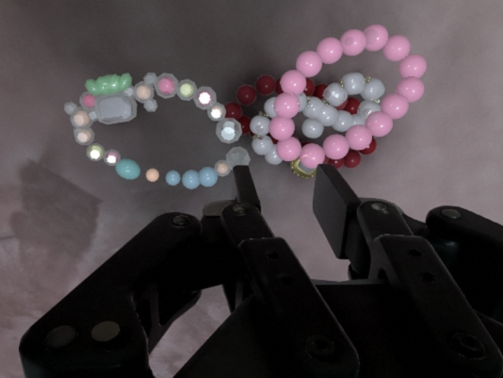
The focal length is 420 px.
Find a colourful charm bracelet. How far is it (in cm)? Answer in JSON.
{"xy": [102, 97], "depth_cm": 20.4}
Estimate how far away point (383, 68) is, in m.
0.208
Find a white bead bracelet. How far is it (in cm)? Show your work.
Location: (350, 83)
Endpoints: (305, 114), (384, 90)
Size in pixels = √((384 − 305)² + (114 − 90)²) = 83 px
True size ≈ 3.8 cm
Distance from the camera = focal length × true size / size in pixels = 420 × 3.8 / 83 = 19.2 cm
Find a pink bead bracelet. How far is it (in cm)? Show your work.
Location: (380, 123)
Endpoints: (274, 138), (408, 52)
Size in pixels = √((408 − 274)² + (138 − 52)²) = 159 px
True size ≈ 7.4 cm
Distance from the camera = focal length × true size / size in pixels = 420 × 7.4 / 159 = 19.5 cm
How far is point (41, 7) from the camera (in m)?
0.195
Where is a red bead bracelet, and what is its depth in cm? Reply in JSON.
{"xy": [267, 83], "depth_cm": 20.1}
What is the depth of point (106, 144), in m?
0.224
